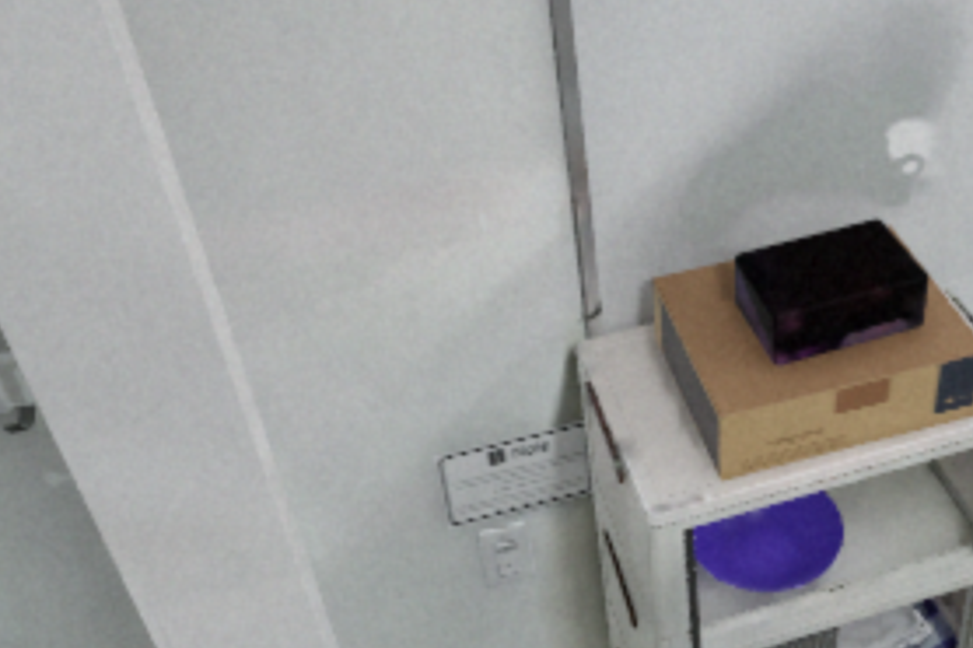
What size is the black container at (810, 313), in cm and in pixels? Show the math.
Real span: about 19.9 cm
Edges: (742, 313), (920, 268)
Apparent span = sqrt((920 - 742)^2 + (313 - 268)^2) = 184 px
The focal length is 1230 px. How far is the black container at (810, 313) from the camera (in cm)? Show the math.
Distance = focal length * real span / apparent span = 1230 * 19.9 / 184 = 133.0 cm
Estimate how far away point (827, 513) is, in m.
1.587
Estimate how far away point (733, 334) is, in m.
1.367
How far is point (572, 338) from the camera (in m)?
1.550
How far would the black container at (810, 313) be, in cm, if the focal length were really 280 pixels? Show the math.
Distance = focal length * real span / apparent span = 280 * 19.9 / 184 = 30.3 cm
